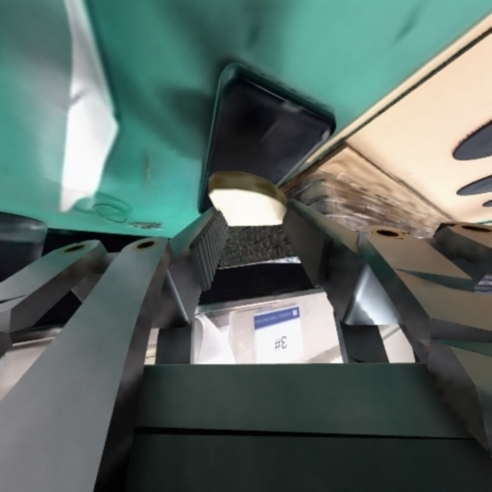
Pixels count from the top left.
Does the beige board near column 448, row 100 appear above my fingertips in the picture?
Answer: yes
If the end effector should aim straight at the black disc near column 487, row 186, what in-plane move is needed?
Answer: 27.7 centimetres to the right, 1.2 centimetres up
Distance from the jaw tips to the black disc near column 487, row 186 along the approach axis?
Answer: 8.5 centimetres
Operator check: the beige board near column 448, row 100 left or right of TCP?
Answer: right
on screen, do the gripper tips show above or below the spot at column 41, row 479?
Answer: above
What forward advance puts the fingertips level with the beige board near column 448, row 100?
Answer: 1.3 centimetres
